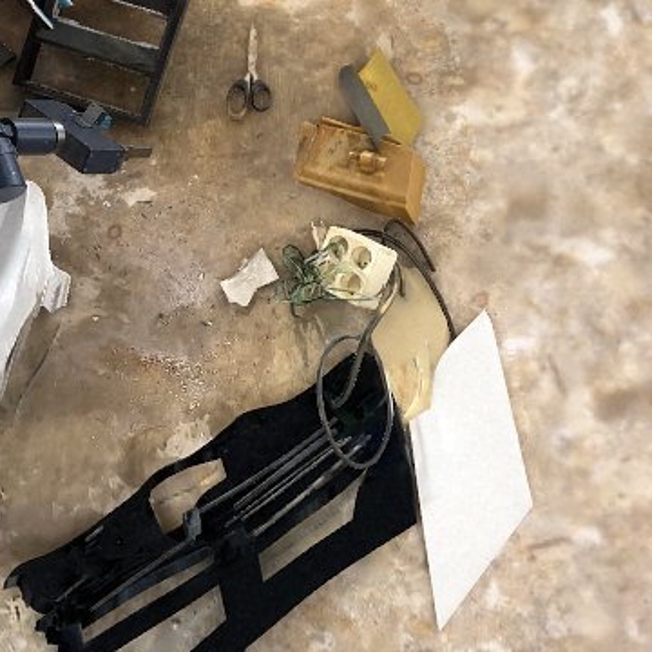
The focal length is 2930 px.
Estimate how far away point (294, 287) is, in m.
4.437
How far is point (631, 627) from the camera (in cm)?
420.7
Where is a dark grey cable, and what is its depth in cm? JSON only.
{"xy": [366, 334], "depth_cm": 434.1}
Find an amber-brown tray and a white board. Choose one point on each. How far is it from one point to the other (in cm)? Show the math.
Amber-brown tray: at (325, 158), depth ≈ 456.6 cm
White board: at (455, 444), depth ≈ 433.7 cm
Offset across the image ≈ 47.0 cm
Depth offset = 456.6 - 433.7 = 22.9 cm
Straight-line distance = √(offset across the image² + depth offset²) = √(47.0² + 22.9²) = 52.3 cm
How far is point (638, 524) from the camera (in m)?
4.274
